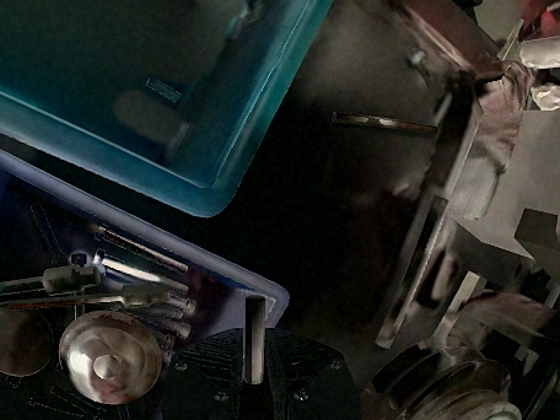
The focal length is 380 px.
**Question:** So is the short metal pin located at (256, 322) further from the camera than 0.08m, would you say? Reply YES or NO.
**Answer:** YES.

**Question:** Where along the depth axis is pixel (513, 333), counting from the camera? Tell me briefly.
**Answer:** In camera coordinates, pixel (513, 333) has a depth of 0.324m.

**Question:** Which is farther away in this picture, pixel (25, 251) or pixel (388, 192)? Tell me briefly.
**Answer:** Between pixel (388, 192) and pixel (25, 251), the one that lies farther from the camera is pixel (388, 192).

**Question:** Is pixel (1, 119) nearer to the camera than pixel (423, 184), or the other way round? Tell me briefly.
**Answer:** Between pixel (423, 184) and pixel (1, 119), the one that comes first in depth is pixel (1, 119).

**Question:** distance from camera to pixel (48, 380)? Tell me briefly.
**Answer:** The depth of pixel (48, 380) is 0.234m.

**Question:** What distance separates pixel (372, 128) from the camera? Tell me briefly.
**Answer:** The distance from the camera to pixel (372, 128) is 0.307m.

